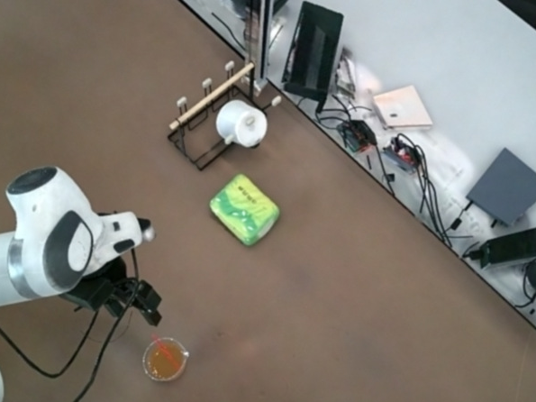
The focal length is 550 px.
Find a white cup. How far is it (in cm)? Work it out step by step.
Position in the image: (240, 111)
Opposite edges: (219, 112), (263, 135)
Size in the image = √((263 − 219)² + (135 − 112)²) = 50 px
True size ≈ 11.3 cm
Distance = focal length × true size / size in the image = 550 × 11.3 / 50 = 124.3 cm
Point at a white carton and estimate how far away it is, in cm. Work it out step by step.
Position in the image: (412, 111)
Opposite edges: (380, 122), (422, 102)
Size in the image = √((422 − 380)² + (122 − 102)²) = 47 px
True size ≈ 12.9 cm
Distance = focal length × true size / size in the image = 550 × 12.9 / 47 = 151.0 cm
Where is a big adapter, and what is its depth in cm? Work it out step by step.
Position in the image: (493, 254)
Opposite edges: (513, 233), (520, 263)
Size in the image = √((520 − 513)² + (263 − 233)²) = 31 px
True size ≈ 7.2 cm
Distance = focal length × true size / size in the image = 550 × 7.2 / 31 = 127.7 cm
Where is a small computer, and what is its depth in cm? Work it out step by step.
Position in the image: (513, 177)
Opposite edges: (484, 172), (529, 207)
Size in the image = √((529 − 484)² + (207 − 172)²) = 57 px
True size ≈ 14.0 cm
Distance = focal length × true size / size in the image = 550 × 14.0 / 57 = 135.1 cm
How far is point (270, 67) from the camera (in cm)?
150.4
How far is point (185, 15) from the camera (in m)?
1.530
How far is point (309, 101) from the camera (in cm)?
147.4
